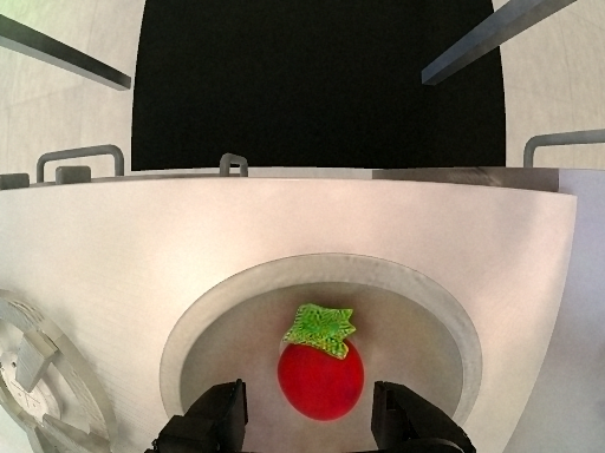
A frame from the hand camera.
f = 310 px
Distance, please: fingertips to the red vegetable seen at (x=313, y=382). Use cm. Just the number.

2.5

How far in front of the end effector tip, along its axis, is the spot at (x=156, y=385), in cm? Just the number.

1.5

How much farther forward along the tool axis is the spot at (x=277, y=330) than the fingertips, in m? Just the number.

0.068

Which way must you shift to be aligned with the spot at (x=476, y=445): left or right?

right

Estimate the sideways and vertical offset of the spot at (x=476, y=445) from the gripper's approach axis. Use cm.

10.4 to the right, 5.9 down

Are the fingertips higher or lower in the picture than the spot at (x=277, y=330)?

lower

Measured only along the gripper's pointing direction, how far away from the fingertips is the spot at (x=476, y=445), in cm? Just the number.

2.8

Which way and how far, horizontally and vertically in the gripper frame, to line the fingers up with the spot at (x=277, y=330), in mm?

19 to the left, 14 up

